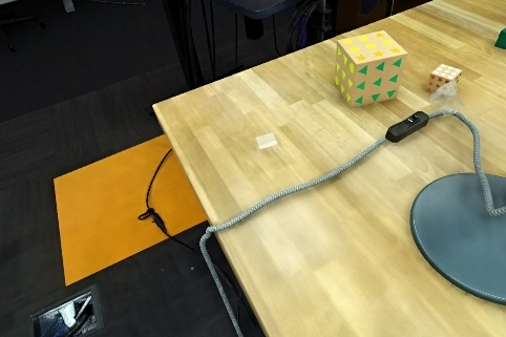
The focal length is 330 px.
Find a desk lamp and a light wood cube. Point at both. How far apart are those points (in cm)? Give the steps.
Desk lamp: pixel (444, 233), depth ≈ 32.4 cm
Light wood cube: pixel (358, 57), depth ≈ 43.3 cm
Offset across the image ≈ 22.0 cm
Depth offset = 43.3 − 32.4 = 10.9 cm
Total distance = √(offset across the image² + depth offset²) = √(22.0² + 10.9²) = 24.6 cm
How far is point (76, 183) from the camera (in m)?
1.49
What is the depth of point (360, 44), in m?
0.45
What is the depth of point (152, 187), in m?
1.42
